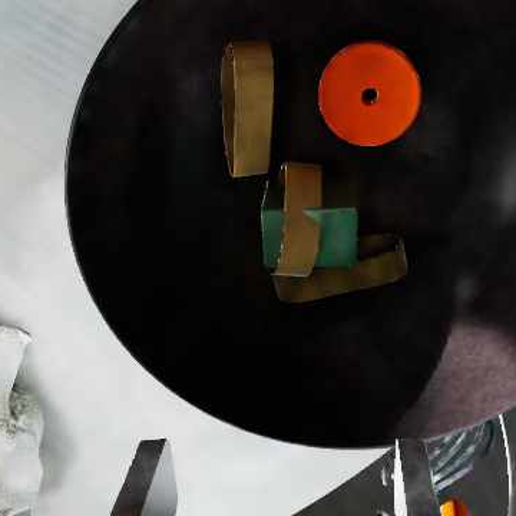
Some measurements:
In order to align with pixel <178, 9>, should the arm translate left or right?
left

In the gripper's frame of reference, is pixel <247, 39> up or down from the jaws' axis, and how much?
up by 3.0 inches

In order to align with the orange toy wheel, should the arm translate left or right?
right

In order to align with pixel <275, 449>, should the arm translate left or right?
left

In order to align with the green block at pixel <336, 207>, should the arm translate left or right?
right

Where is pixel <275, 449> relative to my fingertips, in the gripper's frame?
left by 0.8 inches, then down by 4.9 inches, then forward by 4.8 inches

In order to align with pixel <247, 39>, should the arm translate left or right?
left

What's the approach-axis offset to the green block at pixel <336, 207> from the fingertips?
roughly 3.6 inches

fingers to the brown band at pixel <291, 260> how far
roughly 3.4 inches

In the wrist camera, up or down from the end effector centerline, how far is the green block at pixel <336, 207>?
up by 0.9 inches

